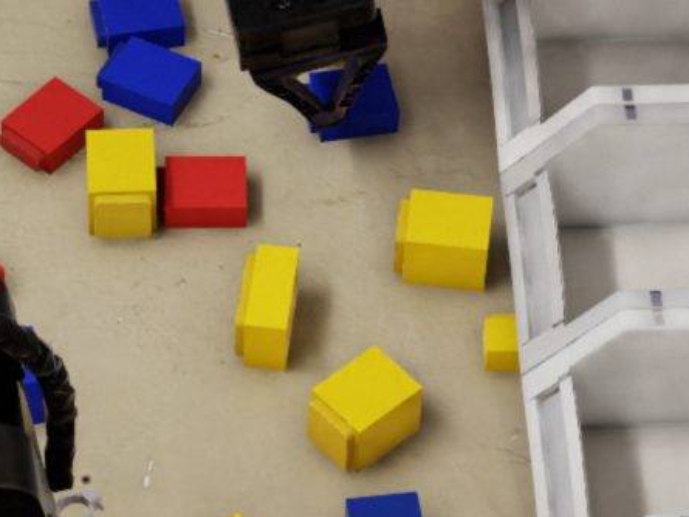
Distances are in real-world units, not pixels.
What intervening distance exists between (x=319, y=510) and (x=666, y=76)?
1.028ft

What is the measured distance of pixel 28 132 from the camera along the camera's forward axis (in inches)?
67.81

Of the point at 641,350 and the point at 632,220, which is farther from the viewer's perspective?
the point at 632,220

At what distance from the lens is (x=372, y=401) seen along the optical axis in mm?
1608

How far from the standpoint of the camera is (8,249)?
1.70 metres

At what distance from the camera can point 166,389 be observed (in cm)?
164.8

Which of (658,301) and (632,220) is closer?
(658,301)

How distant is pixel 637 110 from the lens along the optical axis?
1.66 meters

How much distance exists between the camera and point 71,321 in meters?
1.67

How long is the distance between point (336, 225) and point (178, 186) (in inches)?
3.06

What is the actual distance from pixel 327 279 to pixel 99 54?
7.04 inches

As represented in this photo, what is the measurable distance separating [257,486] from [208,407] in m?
0.05

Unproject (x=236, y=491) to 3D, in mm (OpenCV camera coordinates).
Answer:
(-49, 105, 1614)

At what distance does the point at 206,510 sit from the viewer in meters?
1.61

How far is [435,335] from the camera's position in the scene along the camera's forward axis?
5.492ft

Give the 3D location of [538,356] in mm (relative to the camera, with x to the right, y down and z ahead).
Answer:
(87, 44, 1618)
